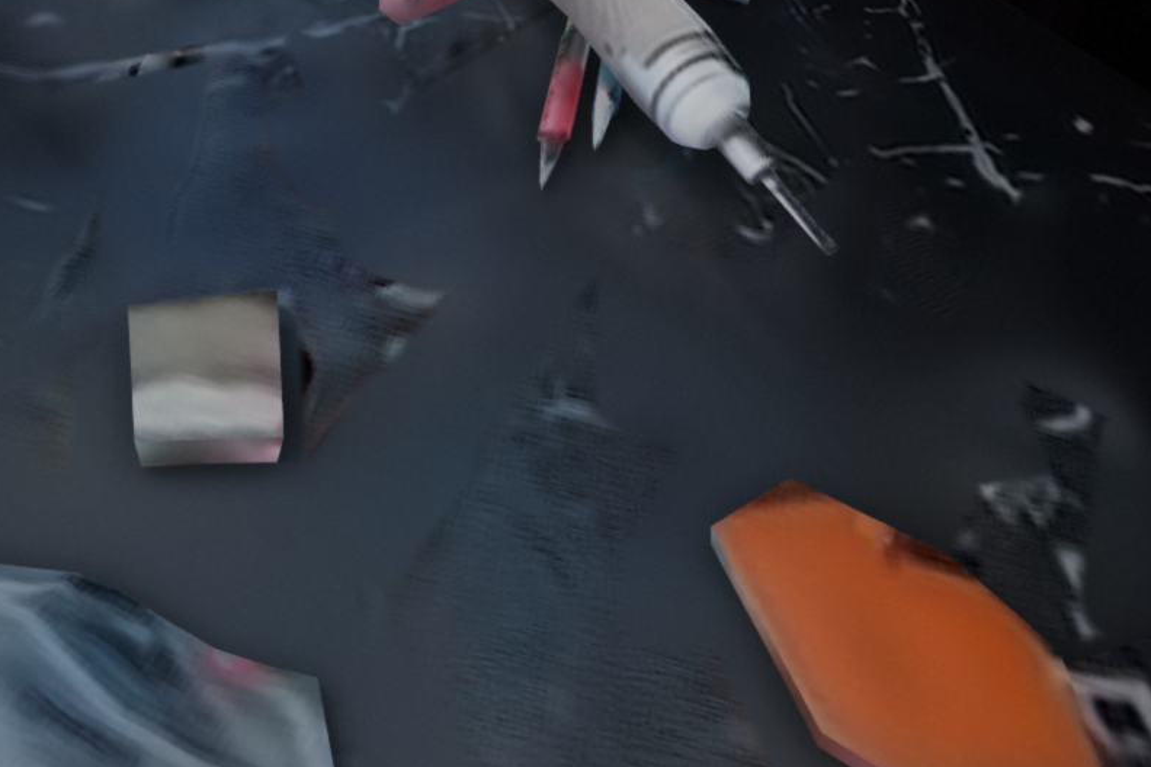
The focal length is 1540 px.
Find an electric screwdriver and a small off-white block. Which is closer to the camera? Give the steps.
Electric screwdriver: at (707, 84), depth ≈ 37.3 cm
Small off-white block: at (231, 376), depth ≈ 31.0 cm
Comparison: 31.0 < 37.3
Closer to the camera: small off-white block
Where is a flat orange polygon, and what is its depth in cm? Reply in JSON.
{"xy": [941, 686], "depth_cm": 27.6}
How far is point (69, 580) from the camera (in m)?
0.272
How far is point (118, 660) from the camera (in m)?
0.259
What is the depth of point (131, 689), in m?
0.255
